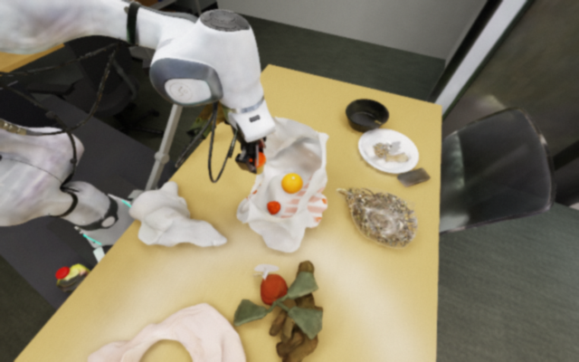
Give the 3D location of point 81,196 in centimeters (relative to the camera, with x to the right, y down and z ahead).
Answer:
(-56.9, 4.3, 61.2)

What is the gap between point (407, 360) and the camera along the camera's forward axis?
0.527m

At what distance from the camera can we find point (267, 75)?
1181 mm

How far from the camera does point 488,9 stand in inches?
45.01

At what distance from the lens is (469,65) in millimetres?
1348

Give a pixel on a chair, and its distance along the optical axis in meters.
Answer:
[481, 186], 0.801 meters

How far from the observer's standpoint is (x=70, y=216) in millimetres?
615

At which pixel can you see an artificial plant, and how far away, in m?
(247, 308), 0.563 m

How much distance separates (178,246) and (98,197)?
0.278 m

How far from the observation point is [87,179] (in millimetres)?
949

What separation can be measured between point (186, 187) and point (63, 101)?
1.093 m

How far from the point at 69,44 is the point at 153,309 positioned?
4.856 feet

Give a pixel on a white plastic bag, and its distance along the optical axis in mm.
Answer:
(287, 225), 647 mm

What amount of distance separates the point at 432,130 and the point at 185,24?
99.2 cm

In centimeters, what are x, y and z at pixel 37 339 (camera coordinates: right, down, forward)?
(-60.5, 38.1, 53.6)

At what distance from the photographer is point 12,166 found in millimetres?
483

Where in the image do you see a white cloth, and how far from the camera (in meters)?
(158,225), 0.614 meters

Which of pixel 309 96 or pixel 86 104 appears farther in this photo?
pixel 86 104

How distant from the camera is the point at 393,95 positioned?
1105mm

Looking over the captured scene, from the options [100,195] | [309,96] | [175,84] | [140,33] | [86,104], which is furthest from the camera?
[86,104]

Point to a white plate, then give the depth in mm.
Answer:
(400, 154), 867 mm

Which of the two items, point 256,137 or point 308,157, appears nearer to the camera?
point 256,137
